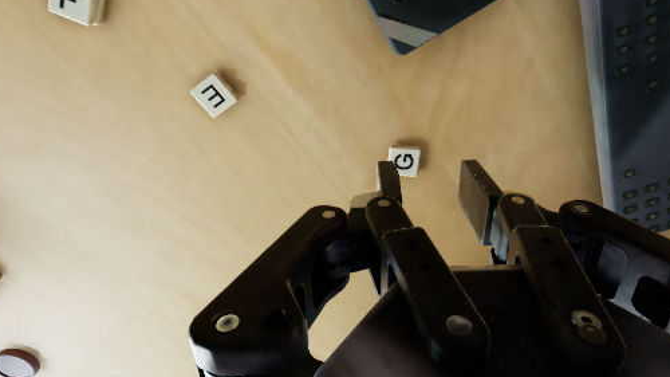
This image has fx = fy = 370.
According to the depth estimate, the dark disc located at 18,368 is 31.8 cm from the camera.
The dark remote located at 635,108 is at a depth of 17.8 cm.
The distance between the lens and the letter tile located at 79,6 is 18.6 cm.
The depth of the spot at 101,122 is 22.4 cm.
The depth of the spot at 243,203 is 24.5 cm.
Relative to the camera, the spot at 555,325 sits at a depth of 7.2 cm.
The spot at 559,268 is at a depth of 8.4 cm.
